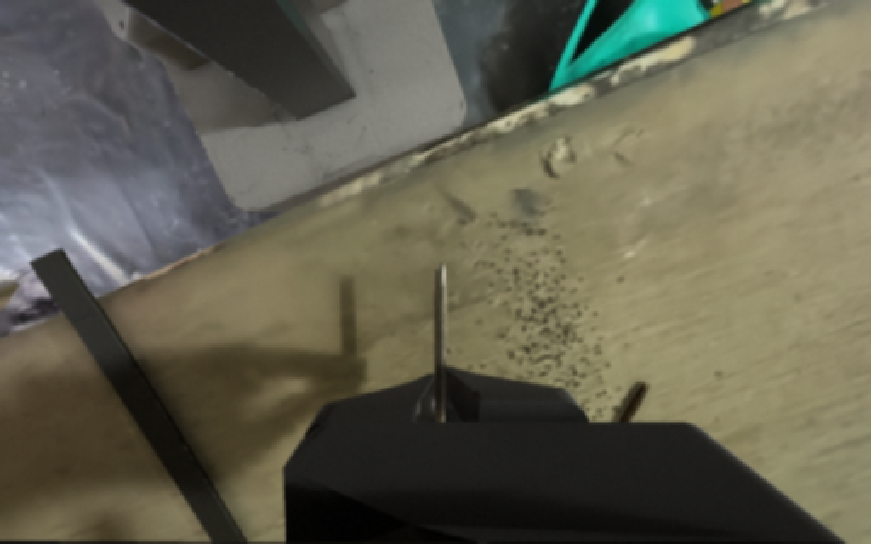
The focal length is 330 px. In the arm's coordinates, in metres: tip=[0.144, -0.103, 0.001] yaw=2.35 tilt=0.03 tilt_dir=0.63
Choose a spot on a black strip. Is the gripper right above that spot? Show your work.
Black strip: pixel (121, 376)
Where the gripper would land: (439, 348)
Gap right in the picture ≈ -0.163 m
Gap up in the picture ≈ -0.013 m
Picture right, in the arm's axes = (cos(yaw), sin(yaw)) = (cos(2.35), sin(2.35)) = (-0.703, 0.711)
Picture up, in the arm's axes = (-sin(yaw), cos(yaw)) = (-0.711, -0.703)
Move = gap right * picture right + gap up * picture up = -0.163 * (-0.703, 0.711) + (-0.013) * (-0.711, -0.703) = (0.124, -0.107) m
Goal = tip + move = (0.144, -0.103) + (0.124, -0.107) = (0.268, -0.210) m
Distance to move = sqrt(0.124^2 + (-0.107)^2) = 0.164 m
Lined up (within 0.02 m)? 0.164 >= 0.02, so no
